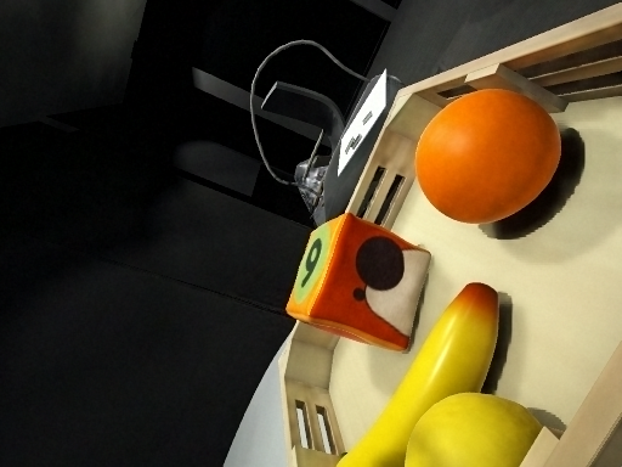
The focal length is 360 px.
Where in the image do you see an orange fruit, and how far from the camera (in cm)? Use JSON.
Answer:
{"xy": [464, 162], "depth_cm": 17.1}

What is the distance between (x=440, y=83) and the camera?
25.2cm

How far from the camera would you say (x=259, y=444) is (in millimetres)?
526

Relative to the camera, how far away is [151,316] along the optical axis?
5.122 ft

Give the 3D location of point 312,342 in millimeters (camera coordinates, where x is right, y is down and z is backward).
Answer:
(2, 114, -375)

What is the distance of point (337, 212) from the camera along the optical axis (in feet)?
3.755

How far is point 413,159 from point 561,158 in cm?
16.0

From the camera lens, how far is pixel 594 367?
0.139 m

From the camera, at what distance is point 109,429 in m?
1.077

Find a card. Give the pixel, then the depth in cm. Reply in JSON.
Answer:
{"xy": [374, 103], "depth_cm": 113.2}

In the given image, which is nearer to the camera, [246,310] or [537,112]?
[537,112]

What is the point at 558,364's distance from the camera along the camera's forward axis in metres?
0.152

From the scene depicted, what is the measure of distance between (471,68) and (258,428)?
1.841ft

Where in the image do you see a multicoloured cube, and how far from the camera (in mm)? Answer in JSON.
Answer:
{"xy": [356, 303], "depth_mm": 244}

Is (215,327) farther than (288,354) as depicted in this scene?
Yes

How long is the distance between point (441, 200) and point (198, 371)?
1.433 meters

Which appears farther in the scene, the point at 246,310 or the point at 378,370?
the point at 246,310

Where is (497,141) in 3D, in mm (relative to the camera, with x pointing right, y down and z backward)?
(85, -42, -163)

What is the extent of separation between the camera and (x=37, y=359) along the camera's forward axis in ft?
3.859

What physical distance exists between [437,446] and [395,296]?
0.131 metres
